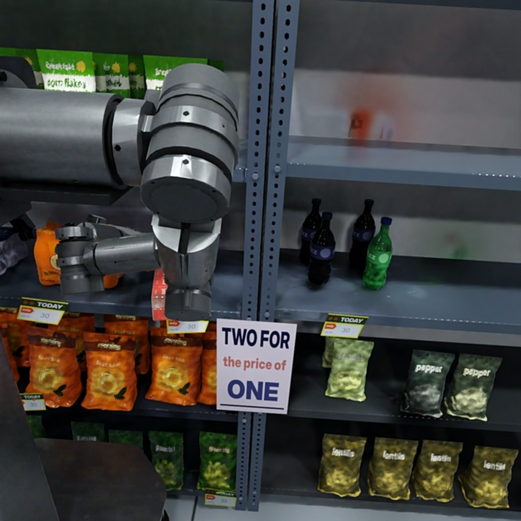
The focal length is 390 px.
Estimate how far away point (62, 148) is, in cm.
39.0
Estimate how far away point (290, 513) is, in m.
1.393
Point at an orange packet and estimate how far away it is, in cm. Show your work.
Position in the image: (175, 388)
Edge pixels: (151, 364), (199, 368)
Apparent size = √((199 - 151)² + (368 - 364)²) = 48 px
Physical size ≈ 15.2 cm
Depth = focal length × physical size / apparent size = 390 × 15.2 / 48 = 123.5 cm
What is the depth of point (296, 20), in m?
0.719
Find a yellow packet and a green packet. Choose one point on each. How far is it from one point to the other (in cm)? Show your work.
Yellow packet: pixel (393, 466), depth ≈ 131.8 cm
Green packet: pixel (166, 465), depth ≈ 133.8 cm
Difference across the image ≈ 77.8 cm
Depth difference = 133.8 - 131.8 = 2.0 cm
Total distance = √(difference across the image² + depth difference²) = √(77.8² + 2.0²) = 77.8 cm
